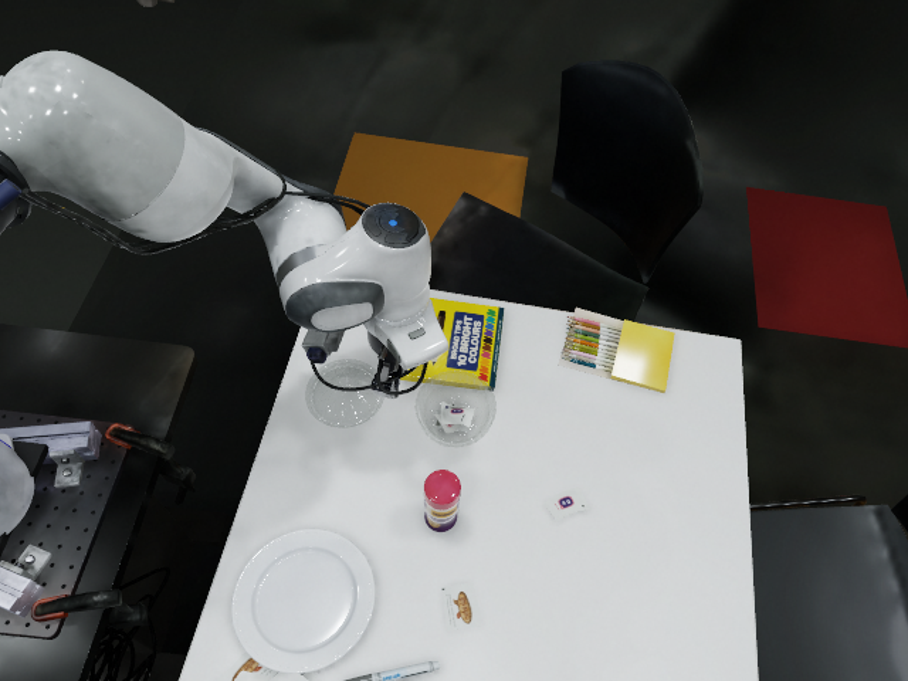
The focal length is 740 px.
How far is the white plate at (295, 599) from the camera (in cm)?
97.1
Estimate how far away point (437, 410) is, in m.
1.176
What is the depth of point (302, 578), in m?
1.023
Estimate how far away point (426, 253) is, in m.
0.837
